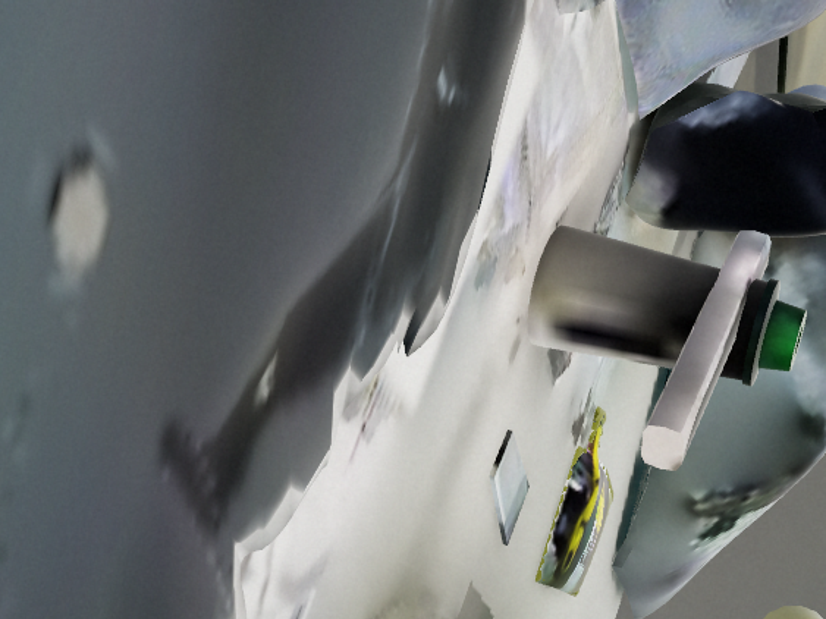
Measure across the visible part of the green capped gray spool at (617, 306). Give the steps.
Actual size ≈ 5.7 cm
Opposite edges: (604, 356), (635, 245)
Size in pixels = √((635 - 604)² + (356 - 245)²) = 115 px
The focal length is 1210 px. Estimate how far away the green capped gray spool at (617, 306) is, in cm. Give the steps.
Distance = focal length × actual size / size in pixels = 1210 × 5.7 / 115 = 60.0 cm
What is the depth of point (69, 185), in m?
0.213
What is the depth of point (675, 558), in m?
1.035
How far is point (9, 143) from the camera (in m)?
0.197
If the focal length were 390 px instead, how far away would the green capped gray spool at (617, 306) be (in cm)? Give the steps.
Distance = focal length × actual size / size in pixels = 390 × 5.7 / 115 = 19.3 cm
